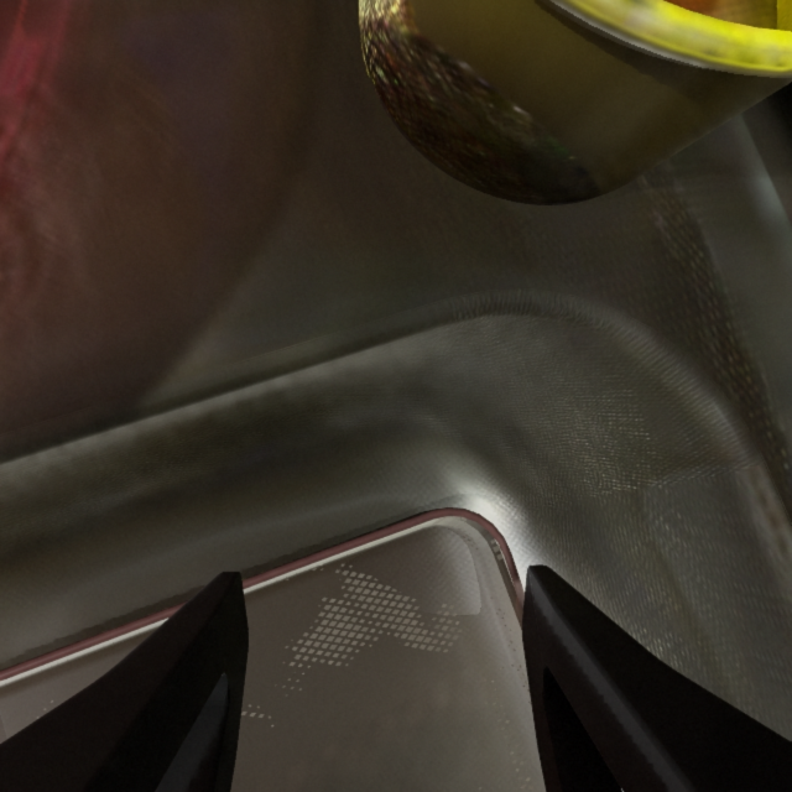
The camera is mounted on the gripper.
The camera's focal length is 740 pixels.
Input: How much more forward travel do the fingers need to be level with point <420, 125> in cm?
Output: That'd be 9.4 centimetres.
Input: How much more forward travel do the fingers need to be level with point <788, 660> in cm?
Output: That'd be 5.3 centimetres.
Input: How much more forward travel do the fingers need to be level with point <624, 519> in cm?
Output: That'd be 11.3 centimetres.
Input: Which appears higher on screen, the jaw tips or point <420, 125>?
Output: In the photo, point <420, 125> appears higher than the jaw tips.
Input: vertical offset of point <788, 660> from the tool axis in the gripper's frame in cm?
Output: It's 7.1 centimetres down.
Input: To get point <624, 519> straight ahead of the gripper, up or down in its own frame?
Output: Move the gripper down.
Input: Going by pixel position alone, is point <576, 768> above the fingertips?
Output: No.
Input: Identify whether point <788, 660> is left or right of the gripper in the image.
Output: Going by the photo, right.
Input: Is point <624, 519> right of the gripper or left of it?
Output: Right, I think.
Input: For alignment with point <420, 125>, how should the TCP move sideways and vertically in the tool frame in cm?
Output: 0.9 centimetres to the right and 5.8 centimetres up.
